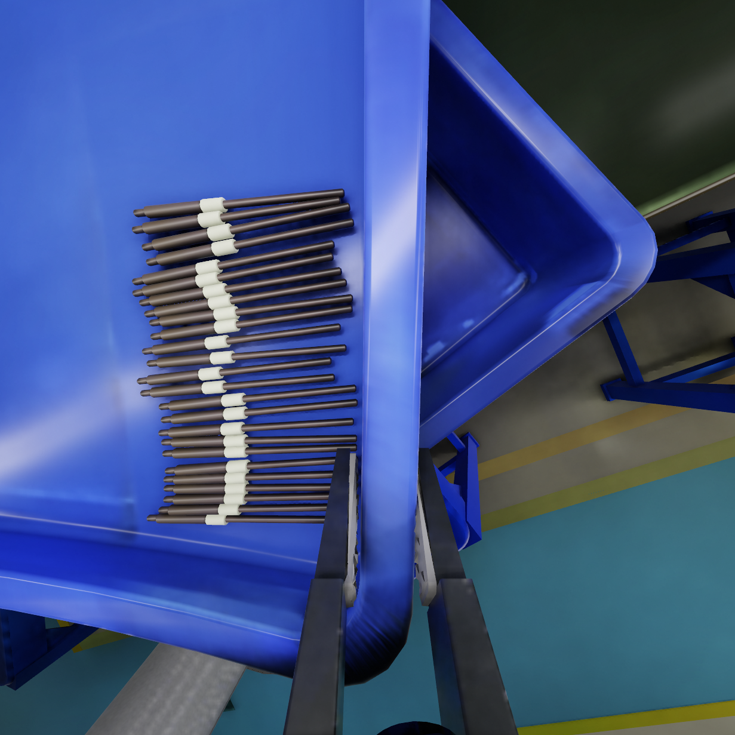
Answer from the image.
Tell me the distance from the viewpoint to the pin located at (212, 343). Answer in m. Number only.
0.13

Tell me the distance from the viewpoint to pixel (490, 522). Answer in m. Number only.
1.03

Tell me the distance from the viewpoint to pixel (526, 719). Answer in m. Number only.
1.09

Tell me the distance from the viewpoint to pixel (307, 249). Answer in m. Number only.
0.12

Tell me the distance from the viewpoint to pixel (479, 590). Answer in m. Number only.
1.07

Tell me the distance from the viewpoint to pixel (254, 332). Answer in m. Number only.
0.13

